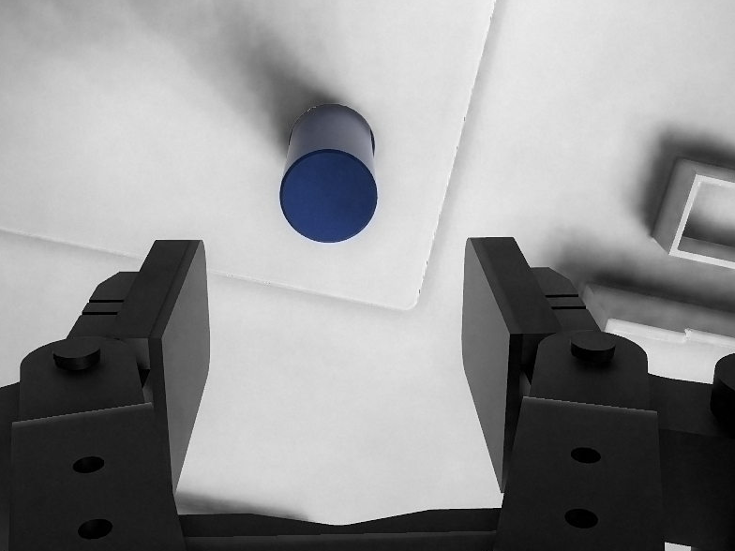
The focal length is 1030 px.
Input: What's the camera's distance to the point at (69, 230) (mm)? Tell me briefly.
Output: About 209 mm from the camera.
Input: From where this photo was taken, how far away is the point at (111, 149) (mm)? Answer in a sentence.
Output: The camera is 203 mm from the point at (111, 149).
Input: Looking at this photo, would you say the point at (108, 472) is nearer to the camera than the point at (377, 307)? Yes or no?
Output: Yes.
Input: Estimate how far from the lens the point at (603, 122) is. [mm] Answer in a sentence.
Output: It's 217 mm away.
Input: Give me the range from the camera to the point at (732, 377). [mm] Answer in a sentence.
Output: The camera is 109 mm from the point at (732, 377).
Input: So how far is the point at (603, 122) from the point at (732, 377) (mm)? Answer in a sentence.
Output: They're about 117 mm apart.
